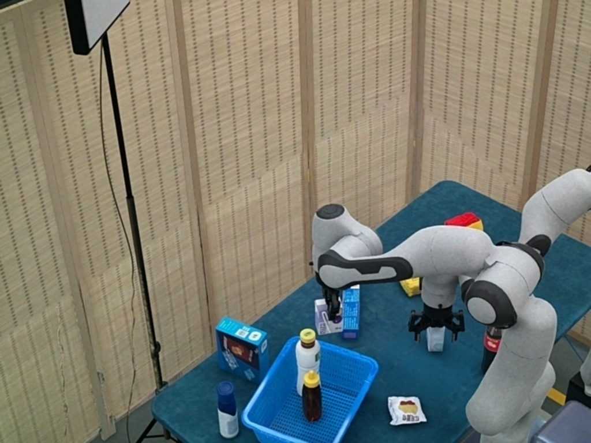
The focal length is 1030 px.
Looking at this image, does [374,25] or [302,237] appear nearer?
[374,25]

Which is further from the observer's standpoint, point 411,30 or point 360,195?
point 360,195

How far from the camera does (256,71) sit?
3309mm

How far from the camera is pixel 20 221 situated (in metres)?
2.92

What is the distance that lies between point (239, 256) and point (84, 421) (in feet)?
2.59

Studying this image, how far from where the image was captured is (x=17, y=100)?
2.73 meters

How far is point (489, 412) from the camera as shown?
2.29 metres

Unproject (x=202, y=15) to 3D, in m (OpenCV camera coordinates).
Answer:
(-0.276, -0.614, 3.059)

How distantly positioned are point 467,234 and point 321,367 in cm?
84.6

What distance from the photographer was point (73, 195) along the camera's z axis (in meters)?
3.03

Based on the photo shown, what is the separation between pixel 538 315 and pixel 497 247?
0.564ft

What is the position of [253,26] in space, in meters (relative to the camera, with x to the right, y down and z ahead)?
(-0.131, -0.609, 3.207)

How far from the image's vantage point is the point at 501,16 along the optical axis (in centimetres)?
341.0

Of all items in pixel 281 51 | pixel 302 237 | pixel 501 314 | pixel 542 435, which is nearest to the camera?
pixel 501 314

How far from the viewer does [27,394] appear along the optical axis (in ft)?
10.66

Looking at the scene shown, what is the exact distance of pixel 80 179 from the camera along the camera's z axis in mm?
3025

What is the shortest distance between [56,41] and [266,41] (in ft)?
2.51

